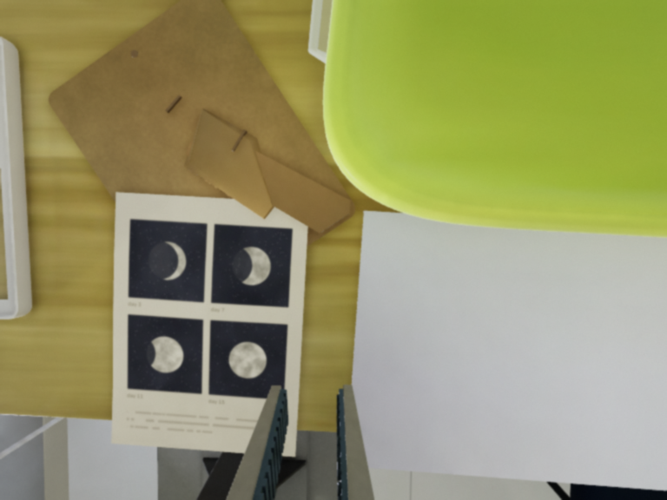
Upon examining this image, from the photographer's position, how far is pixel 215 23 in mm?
208

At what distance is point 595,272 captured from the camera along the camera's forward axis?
21.0 centimetres

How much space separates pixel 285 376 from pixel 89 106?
26.7 centimetres

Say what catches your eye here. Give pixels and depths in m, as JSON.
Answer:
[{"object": "brown backing board", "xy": [197, 93], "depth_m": 0.210}, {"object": "picture sheet", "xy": [200, 268], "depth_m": 0.213}]

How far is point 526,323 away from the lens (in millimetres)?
213

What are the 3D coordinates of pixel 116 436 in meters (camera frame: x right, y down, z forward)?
(-0.180, 0.155, 0.222)

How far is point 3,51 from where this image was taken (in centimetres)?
20.3

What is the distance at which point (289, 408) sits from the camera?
21.9cm

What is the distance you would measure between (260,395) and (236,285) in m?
0.093

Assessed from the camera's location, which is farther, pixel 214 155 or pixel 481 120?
pixel 214 155

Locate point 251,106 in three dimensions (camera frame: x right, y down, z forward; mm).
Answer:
(-64, -113, 210)

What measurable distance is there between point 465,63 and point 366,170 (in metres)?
0.074

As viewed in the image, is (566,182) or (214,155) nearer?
(566,182)

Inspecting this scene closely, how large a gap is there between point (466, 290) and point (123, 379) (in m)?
0.289

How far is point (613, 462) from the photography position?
0.216 m

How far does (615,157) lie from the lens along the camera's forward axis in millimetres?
138

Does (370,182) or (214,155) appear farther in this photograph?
(214,155)

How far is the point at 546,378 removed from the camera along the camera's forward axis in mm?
214
